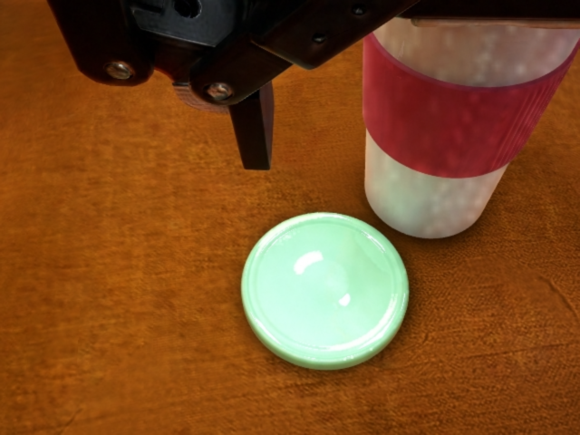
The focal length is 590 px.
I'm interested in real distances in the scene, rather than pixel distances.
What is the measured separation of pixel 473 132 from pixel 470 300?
10.3 cm

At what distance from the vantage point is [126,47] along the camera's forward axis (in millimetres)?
103

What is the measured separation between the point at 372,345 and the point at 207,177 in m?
0.140

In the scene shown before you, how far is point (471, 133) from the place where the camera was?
235 millimetres

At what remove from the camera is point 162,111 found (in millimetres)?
377

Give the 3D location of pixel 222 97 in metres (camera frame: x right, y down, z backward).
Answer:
(-0.013, -0.024, -0.115)

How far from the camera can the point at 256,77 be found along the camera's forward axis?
0.110 metres

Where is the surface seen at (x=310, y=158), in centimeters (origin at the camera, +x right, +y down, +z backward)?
(1.2, -3.6, -35.3)

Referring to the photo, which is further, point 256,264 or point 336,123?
point 336,123

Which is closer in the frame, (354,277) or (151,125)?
(354,277)

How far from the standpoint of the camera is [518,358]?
28.4cm

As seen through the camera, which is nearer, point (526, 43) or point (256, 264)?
point (526, 43)

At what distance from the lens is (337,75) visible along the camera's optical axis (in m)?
0.391

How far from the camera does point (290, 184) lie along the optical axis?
34.3 centimetres

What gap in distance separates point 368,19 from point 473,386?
0.760ft

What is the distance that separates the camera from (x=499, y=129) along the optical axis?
23.4cm

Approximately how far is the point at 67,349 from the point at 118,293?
37mm
